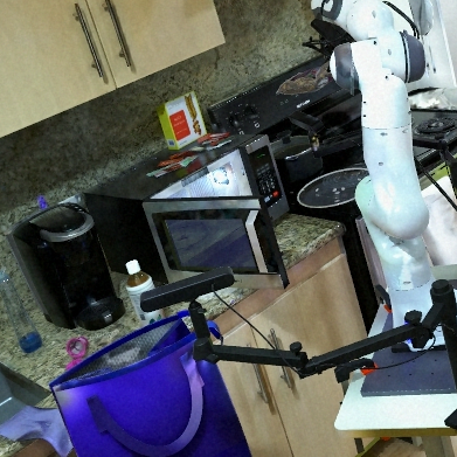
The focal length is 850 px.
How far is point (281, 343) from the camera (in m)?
2.481
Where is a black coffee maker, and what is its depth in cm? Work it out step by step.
Location: (50, 248)
Endpoints: (45, 209), (84, 308)
Size in the image = √((84 − 45)² + (308 − 209)²) = 106 px
Actual size ≈ 29.9 cm
Distance = focal length × actual size / size in the image = 850 × 29.9 / 106 = 239.8 cm
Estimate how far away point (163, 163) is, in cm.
259.0
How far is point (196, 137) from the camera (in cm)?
275.2
